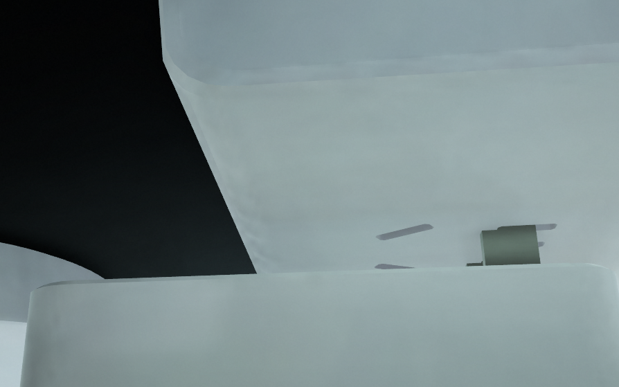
How much distance separates the camera from the spot at 48,145, in cm? Roughly is fine. Digits only.

11

I need to know: is the spot at 611,355 nearer the camera than the spot at 84,187 is?

Yes.

Range to the spot at 55,264, in cm? Roughly is fine. Digits only.

14

depth of the spot at 451,292
[cm] Roughly is fine. Digits only.

8

Need to know the nearer one: the spot at 611,97 or the spot at 149,3.

spot at 611,97

what's the real distance the spot at 84,187 to the spot at 149,3
[cm] Roughly is fine. Digits only.

4

